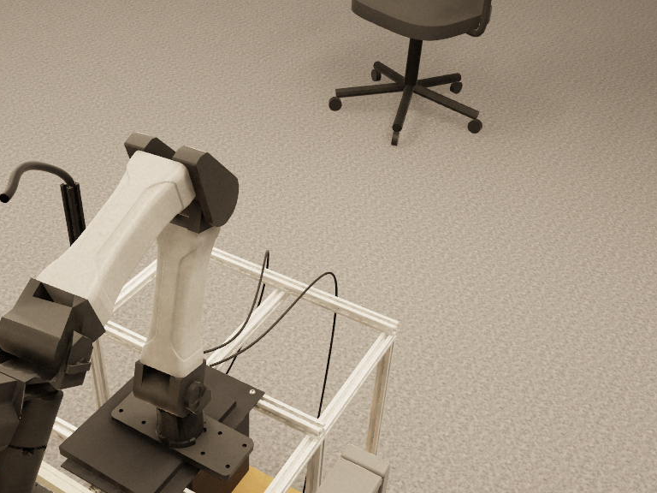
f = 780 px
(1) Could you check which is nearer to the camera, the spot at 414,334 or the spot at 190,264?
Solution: Of the spot at 190,264 and the spot at 414,334, the one nearer the lens is the spot at 190,264.
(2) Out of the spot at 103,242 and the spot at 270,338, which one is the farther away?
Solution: In this photo, of the spot at 103,242 and the spot at 270,338, the more distant one is the spot at 270,338.
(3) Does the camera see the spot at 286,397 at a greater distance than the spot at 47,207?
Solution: No
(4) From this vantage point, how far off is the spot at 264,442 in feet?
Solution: From the look of it, the spot at 264,442 is 6.2 feet from the camera.
